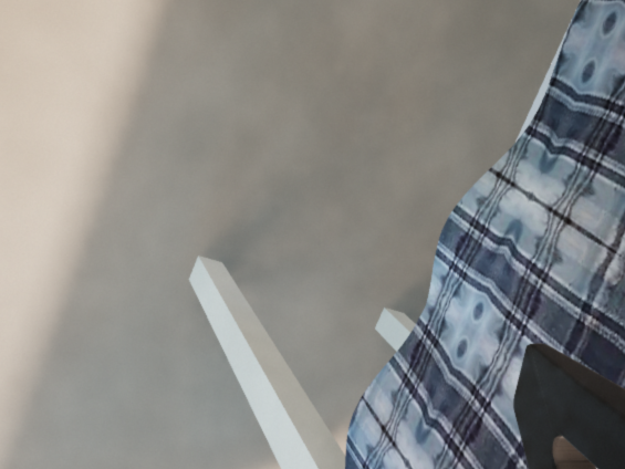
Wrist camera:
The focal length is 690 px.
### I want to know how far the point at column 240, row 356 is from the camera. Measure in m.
0.798

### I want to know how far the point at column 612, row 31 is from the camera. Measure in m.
0.358

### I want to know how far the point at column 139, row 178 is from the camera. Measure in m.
0.957

